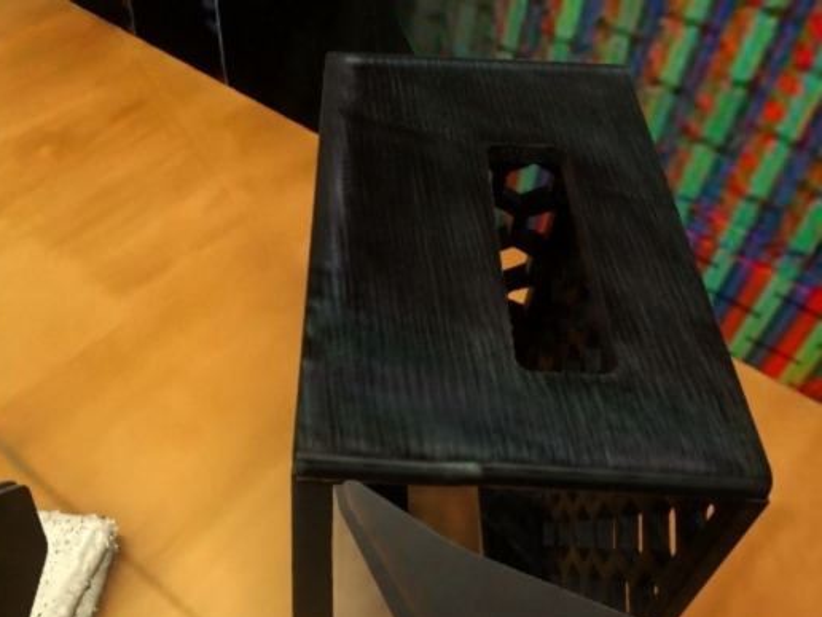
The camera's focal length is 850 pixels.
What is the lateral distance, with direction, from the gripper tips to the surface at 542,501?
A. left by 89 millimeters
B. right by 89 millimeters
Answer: B.
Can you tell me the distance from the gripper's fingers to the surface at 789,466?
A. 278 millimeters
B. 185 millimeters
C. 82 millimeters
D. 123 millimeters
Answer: A.
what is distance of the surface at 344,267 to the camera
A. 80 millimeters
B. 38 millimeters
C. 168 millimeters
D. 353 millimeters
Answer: C.
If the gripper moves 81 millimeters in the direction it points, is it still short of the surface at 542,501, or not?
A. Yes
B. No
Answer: A.
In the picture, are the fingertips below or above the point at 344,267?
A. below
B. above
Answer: A.
